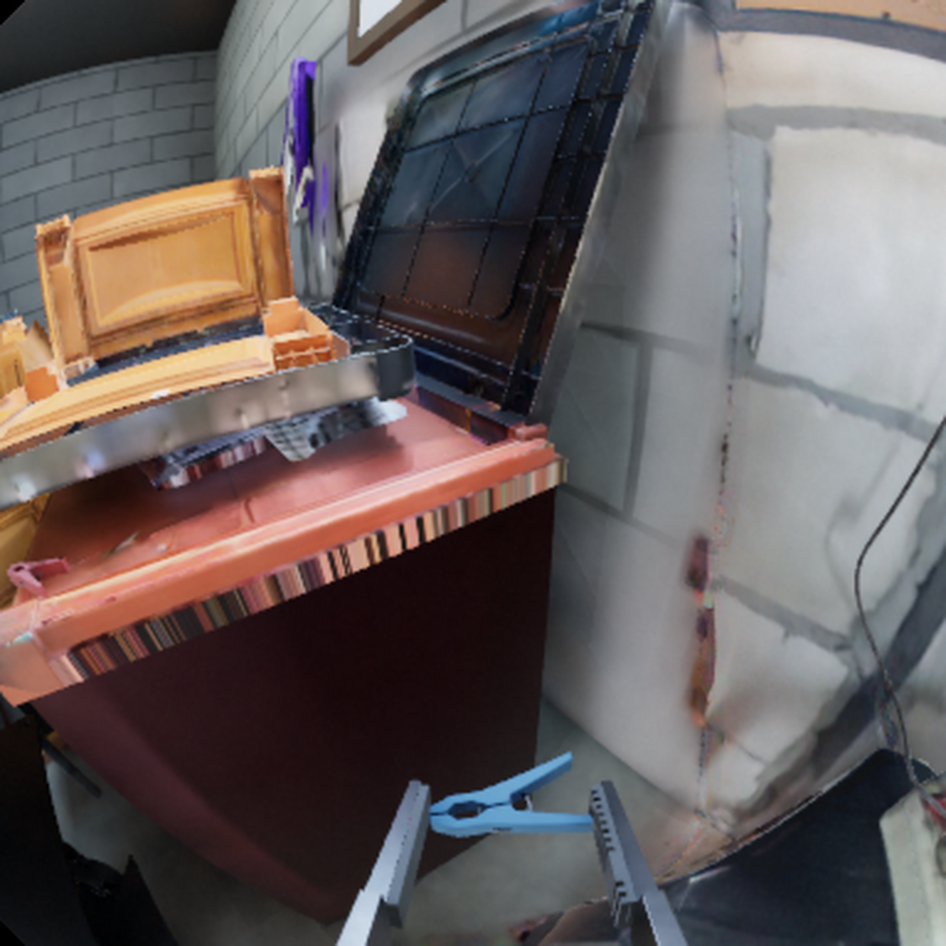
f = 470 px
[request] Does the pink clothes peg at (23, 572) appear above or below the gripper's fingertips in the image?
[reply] Above.
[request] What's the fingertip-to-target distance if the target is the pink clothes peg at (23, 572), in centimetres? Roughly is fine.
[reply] ~30 centimetres.
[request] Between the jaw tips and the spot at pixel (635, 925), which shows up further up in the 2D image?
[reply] The jaw tips.
